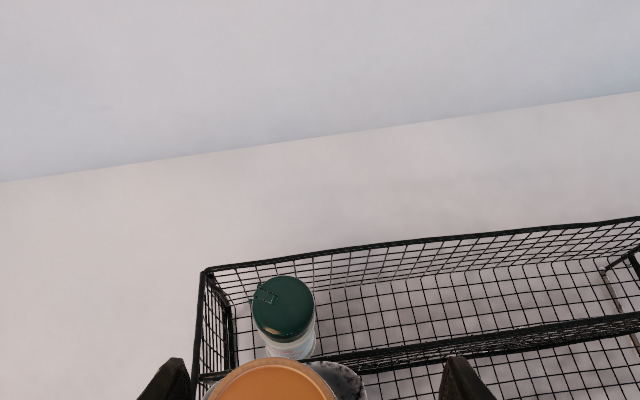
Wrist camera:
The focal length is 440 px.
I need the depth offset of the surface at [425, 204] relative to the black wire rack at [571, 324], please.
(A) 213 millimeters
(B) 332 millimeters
A
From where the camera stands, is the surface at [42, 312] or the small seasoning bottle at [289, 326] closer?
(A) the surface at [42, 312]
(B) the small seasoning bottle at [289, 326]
B
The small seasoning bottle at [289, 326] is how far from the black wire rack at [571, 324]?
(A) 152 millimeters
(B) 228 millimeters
A
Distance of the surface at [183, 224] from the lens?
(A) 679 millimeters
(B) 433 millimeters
B
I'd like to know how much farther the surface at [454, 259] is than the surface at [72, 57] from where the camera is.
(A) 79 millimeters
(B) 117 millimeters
A
